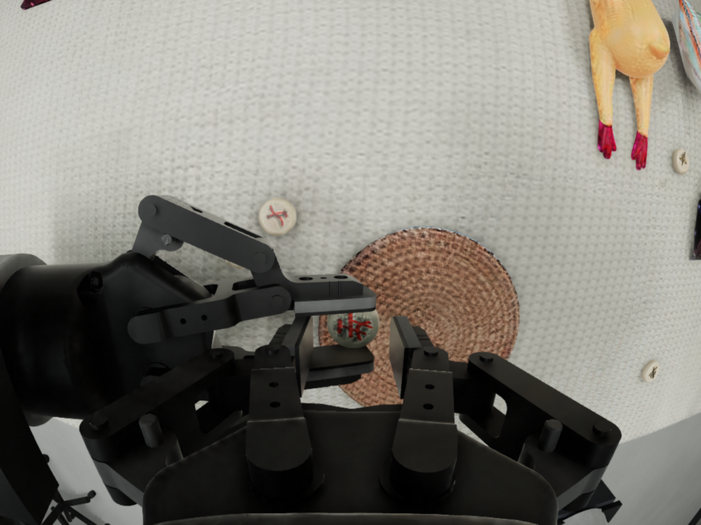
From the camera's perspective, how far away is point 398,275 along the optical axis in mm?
237

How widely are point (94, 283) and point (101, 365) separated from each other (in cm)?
3.6

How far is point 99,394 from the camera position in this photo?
0.108 m

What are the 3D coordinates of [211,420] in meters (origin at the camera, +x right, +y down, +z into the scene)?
(-0.046, 0.052, 0.097)

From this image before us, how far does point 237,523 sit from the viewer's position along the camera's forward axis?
0.075 feet

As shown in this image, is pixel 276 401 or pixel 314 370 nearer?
pixel 276 401

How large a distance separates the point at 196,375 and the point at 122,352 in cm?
6.2

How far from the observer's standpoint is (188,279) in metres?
0.138

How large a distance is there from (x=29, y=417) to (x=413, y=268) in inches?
9.84

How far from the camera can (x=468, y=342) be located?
0.247 meters

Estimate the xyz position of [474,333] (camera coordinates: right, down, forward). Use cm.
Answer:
(9.5, 5.5, 24.6)

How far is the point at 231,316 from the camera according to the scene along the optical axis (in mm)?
128

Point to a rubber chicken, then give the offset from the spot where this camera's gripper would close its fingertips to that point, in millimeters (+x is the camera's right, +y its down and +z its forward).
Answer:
(619, 27), offset (203, -213, 5)

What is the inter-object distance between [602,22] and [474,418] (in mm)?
299

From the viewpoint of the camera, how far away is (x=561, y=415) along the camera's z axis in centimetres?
6.9

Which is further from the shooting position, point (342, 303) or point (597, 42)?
point (597, 42)

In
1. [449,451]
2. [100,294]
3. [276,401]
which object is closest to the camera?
[449,451]

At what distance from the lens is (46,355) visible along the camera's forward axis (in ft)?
0.294
